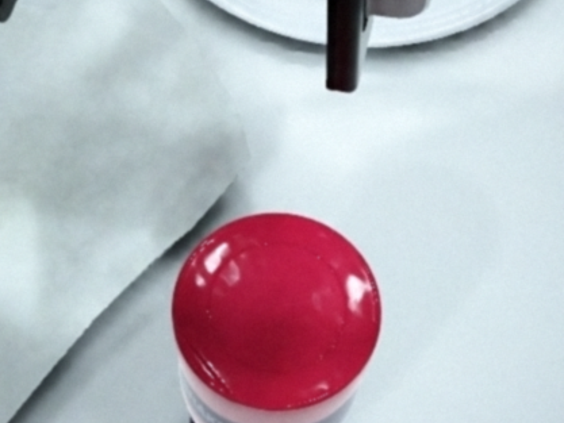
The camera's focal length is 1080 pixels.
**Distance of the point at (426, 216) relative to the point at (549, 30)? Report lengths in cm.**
~10.0cm

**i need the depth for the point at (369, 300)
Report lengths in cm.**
Estimated at 25.6cm.

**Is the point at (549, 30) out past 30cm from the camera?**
Yes

